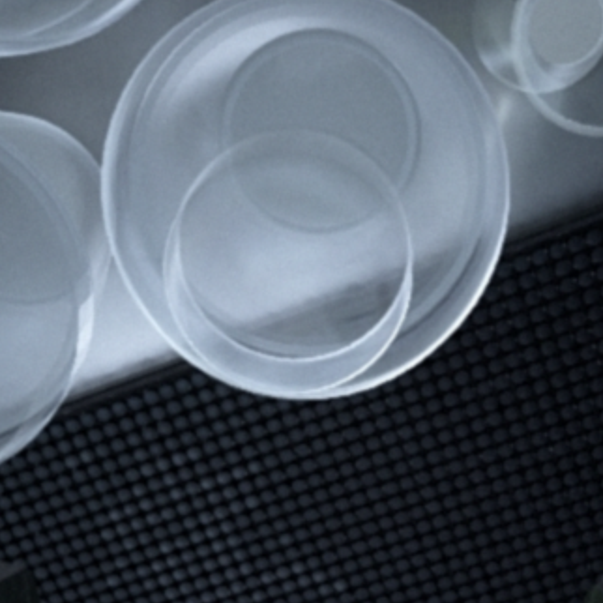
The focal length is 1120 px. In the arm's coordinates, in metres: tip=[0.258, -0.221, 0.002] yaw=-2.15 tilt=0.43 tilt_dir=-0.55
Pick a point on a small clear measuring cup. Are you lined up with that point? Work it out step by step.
Small clear measuring cup: pixel (538, 12)
Spot straight below the gripper: (319, 358)
Error right in the picture ≈ 0.056 m
Error up in the picture ≈ 0.063 m
Picture right, in the arm's axes = (cos(yaw), sin(yaw)) = (cos(-2.15), sin(-2.15)) = (-0.547, -0.837)
Picture up, in the arm's axes = (-sin(yaw), cos(yaw)) = (0.837, -0.547)
Move = error right × picture right + error up × picture up = 0.056 × (-0.547, -0.837) + 0.063 × (0.837, -0.547) = (0.022, -0.081) m
New position = tip + move = (0.258, -0.221) + (0.022, -0.081) = (0.280, -0.302) m
Length of the move = √(0.022² + (-0.081)²) = 0.084 m
Lined up (within 0.02 m)? 0.084 ≥ 0.02, so no
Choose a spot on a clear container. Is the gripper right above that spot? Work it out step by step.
Clear container: pixel (367, 212)
Spot straight below the gripper: (319, 358)
Error right in the picture ≈ 0.008 m
Error up in the picture ≈ 0.035 m
Picture right, in the arm's axes = (cos(yaw), sin(yaw)) = (cos(-2.15), sin(-2.15)) = (-0.547, -0.837)
Picture up, in the arm's axes = (-sin(yaw), cos(yaw)) = (0.837, -0.547)
Move = error right × picture right + error up × picture up = 0.008 × (-0.547, -0.837) + 0.035 × (0.837, -0.547) = (0.025, -0.026) m
New position = tip + move = (0.258, -0.221) + (0.025, -0.026) = (0.283, -0.247) m
Length of the move = √(0.025² + (-0.026)²) = 0.036 m
Lined up (within 0.02 m)? 0.036 ≥ 0.02, so no
